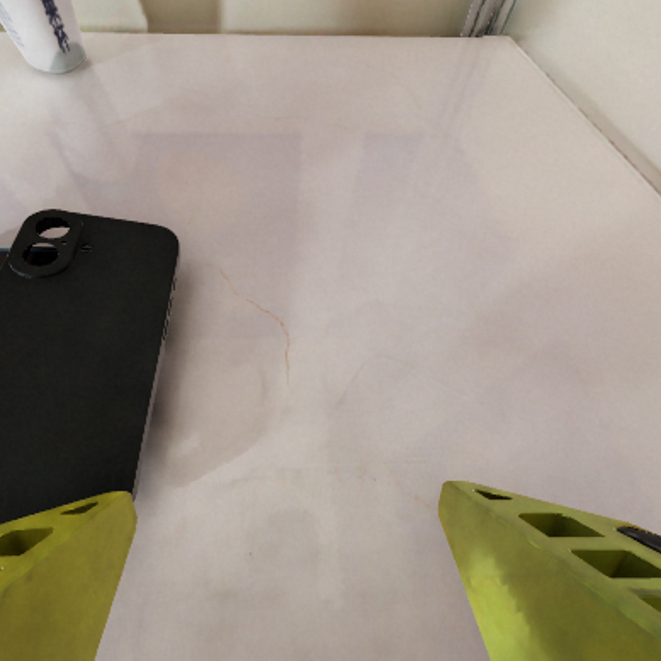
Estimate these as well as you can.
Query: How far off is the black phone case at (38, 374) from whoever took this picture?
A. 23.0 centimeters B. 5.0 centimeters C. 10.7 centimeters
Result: C
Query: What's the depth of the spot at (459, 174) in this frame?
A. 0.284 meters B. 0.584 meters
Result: A
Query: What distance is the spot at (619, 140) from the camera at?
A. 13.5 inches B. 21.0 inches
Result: A
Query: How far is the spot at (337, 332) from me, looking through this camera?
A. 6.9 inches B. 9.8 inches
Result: A
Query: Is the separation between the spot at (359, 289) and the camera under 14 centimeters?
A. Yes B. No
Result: B
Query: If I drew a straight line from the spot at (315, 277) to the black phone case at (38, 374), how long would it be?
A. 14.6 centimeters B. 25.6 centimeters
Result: A
